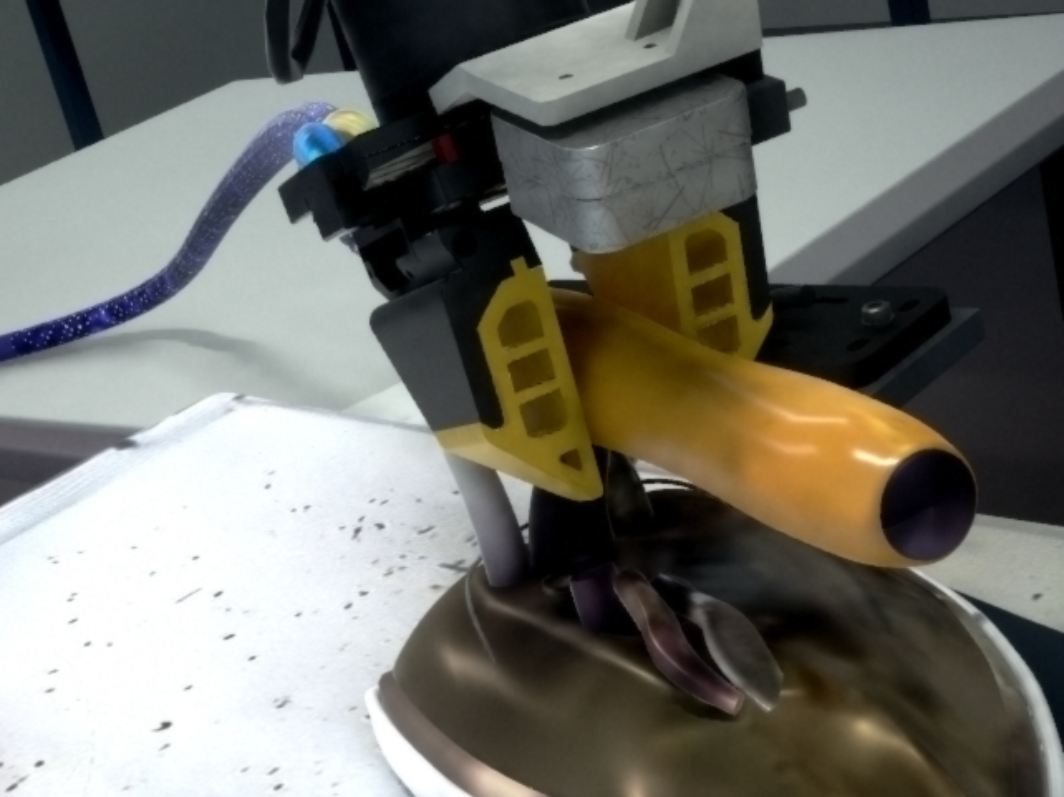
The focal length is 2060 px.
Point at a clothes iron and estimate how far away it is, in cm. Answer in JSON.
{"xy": [819, 690], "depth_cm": 45.0}
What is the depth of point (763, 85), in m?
0.423
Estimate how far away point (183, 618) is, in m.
0.684
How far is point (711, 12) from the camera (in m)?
0.410
